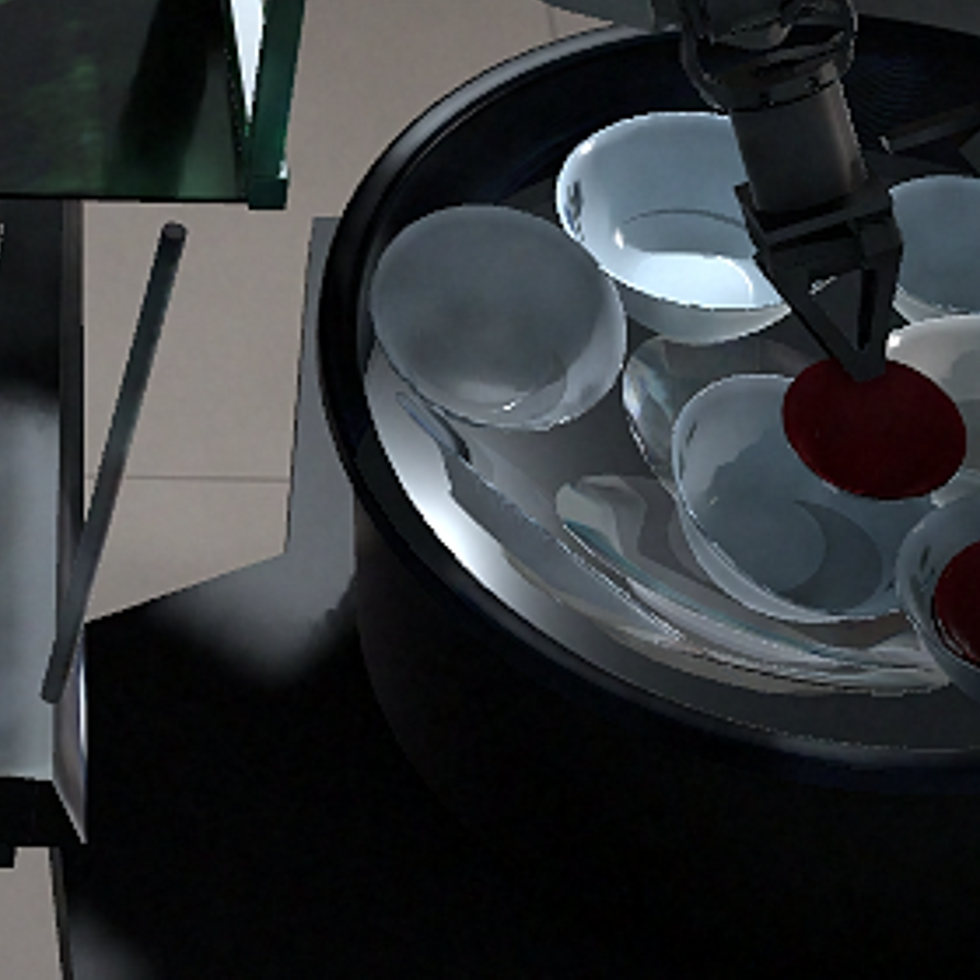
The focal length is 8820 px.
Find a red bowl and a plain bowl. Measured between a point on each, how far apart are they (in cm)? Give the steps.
Red bowl: at (918, 453), depth ≈ 440.3 cm
Plain bowl: at (474, 337), depth ≈ 459.8 cm
Gap in the image plane ≈ 21.1 cm
Depth gap = 459.8 - 440.3 = 19.5 cm
Straight-line distance = sqrt(gap in the image plane^2 + depth gap^2) = sqrt(21.1^2 + 19.5^2) = 28.7 cm
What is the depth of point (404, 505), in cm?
438.8
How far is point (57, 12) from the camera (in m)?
4.16
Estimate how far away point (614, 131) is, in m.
4.67
